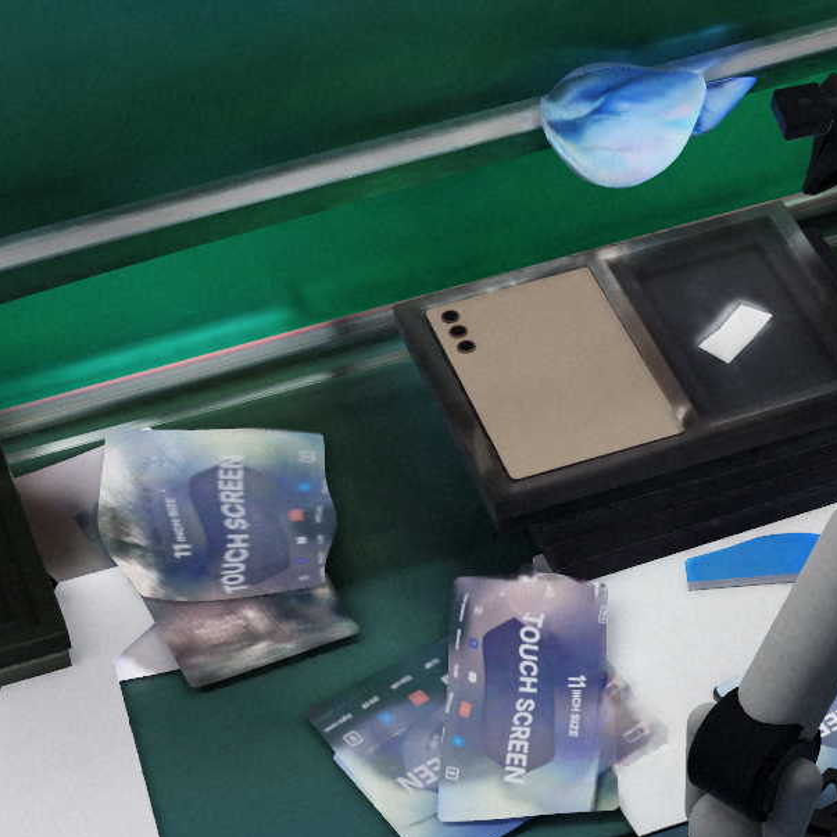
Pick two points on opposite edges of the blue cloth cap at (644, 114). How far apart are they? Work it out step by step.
Actual size: about 10.9 cm
Edges: (637, 184), (650, 68)
Apparent size = sqrt((650 - 637)^2 + (184 - 68)^2) = 117 px
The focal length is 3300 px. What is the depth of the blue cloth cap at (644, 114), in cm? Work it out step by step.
Depth = focal length * actual size / apparent size = 3300 * 10.9 / 117 = 307.4 cm
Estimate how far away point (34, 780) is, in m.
2.889
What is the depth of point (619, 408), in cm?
303.1
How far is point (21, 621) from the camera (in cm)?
296.6
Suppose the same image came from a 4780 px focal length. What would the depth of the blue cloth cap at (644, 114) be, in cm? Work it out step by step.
Depth = focal length * actual size / apparent size = 4780 * 10.9 / 117 = 445.3 cm
